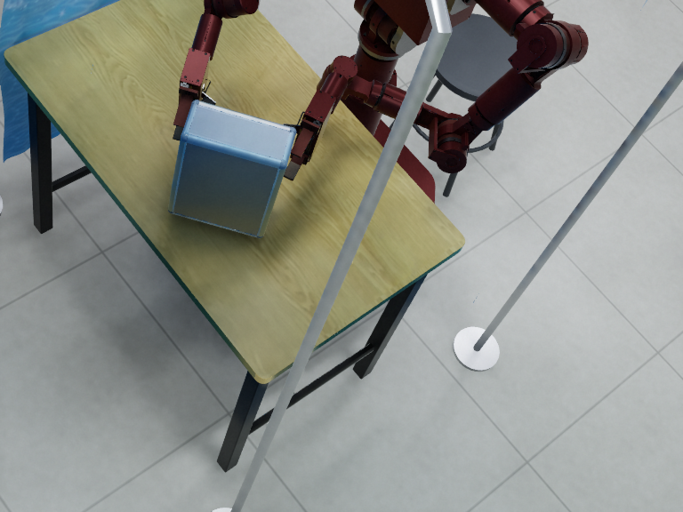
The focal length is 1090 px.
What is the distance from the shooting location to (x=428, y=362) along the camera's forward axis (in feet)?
10.374

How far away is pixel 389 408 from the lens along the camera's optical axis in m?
3.062

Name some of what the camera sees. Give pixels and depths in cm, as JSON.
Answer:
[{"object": "silver mailbox", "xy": [237, 180], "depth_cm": 217.7}]

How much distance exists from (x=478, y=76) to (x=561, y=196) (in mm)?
639

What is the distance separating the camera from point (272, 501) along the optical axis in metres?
2.855

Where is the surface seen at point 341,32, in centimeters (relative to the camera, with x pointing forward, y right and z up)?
(373.3, 0.2, 76.4)

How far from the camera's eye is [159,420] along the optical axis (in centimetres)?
290.0

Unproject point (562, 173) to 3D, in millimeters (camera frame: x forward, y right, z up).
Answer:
(3627, 734, 273)

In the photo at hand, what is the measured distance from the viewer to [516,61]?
6.997 feet

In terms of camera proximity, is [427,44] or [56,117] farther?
[56,117]

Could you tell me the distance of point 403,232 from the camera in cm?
246.7

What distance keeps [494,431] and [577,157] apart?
3.526 ft

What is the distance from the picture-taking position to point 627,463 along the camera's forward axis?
313.5cm

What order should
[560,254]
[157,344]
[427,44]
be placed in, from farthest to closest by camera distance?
[560,254], [157,344], [427,44]

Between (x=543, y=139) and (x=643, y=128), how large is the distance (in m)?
1.415

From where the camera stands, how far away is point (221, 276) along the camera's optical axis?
2311 millimetres

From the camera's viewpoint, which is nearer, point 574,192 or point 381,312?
point 381,312

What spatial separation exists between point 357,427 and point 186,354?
51.2 centimetres
